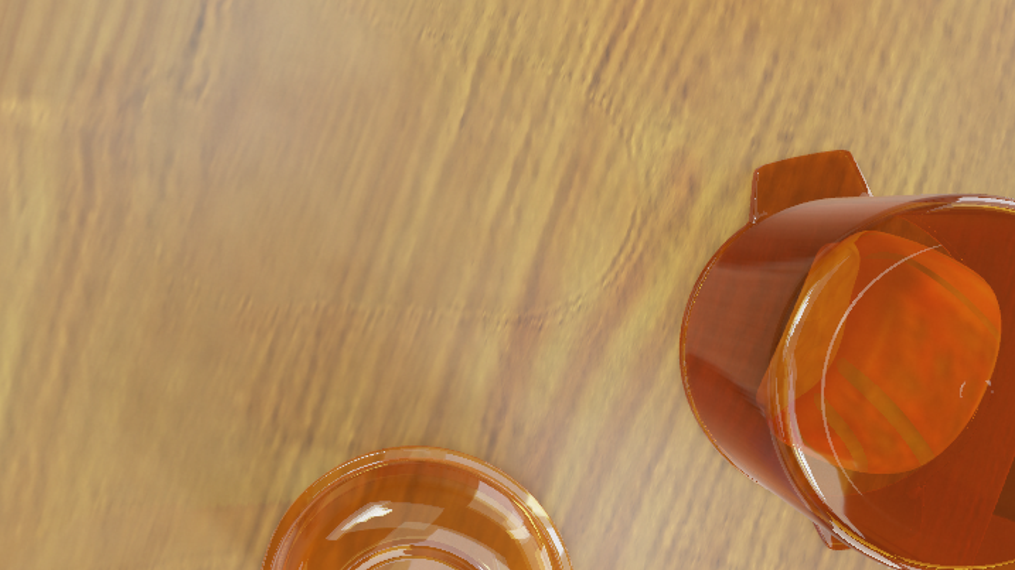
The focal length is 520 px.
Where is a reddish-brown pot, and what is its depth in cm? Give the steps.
Pixel: (807, 375)
Endpoints: (870, 558), (975, 193)
Apparent span = sqrt((975 - 870)**2 + (558 - 193)**2) = 380 px
Physical span ~ 7.7 cm
Distance = focal length * physical span / apparent span = 520 * 7.7 / 380 = 10.5 cm
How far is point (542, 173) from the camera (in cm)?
14.4
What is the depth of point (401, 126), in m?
0.145
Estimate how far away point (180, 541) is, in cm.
14.9
